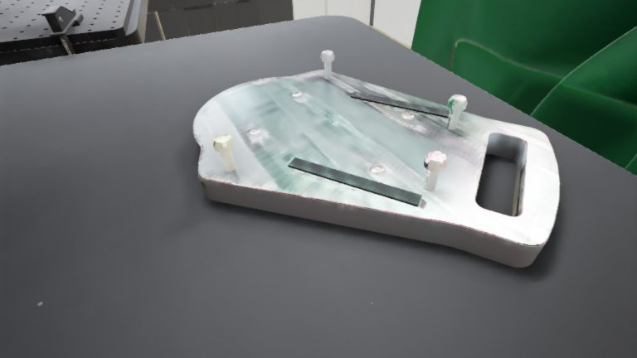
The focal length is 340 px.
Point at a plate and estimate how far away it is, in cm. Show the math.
Pixel: (269, 147)
Opposite edges: (200, 109), (559, 189)
Size in the image = √((559 − 200)² + (189 − 109)²) = 368 px
Physical size ≈ 27.6 cm
Depth = focal length × physical size ÷ size in the image = 340 × 27.6 ÷ 368 = 25.5 cm
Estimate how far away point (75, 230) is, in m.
0.224
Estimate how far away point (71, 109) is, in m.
0.347
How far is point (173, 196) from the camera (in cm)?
24.7
